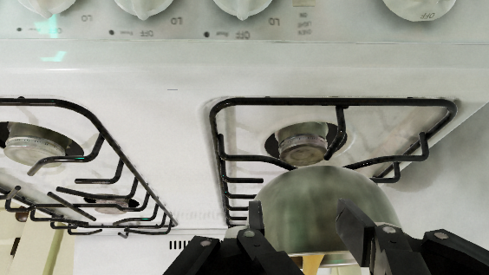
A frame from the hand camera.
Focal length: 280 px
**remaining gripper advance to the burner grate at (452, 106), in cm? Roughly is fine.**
9 cm

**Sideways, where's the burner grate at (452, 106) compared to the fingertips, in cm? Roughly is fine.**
right 15 cm

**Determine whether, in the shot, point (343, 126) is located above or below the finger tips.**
above

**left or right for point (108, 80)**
left

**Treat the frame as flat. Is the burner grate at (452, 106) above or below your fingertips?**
above

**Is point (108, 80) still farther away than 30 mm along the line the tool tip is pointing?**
yes

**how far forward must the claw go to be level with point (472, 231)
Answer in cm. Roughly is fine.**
13 cm

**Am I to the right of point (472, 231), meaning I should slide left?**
no

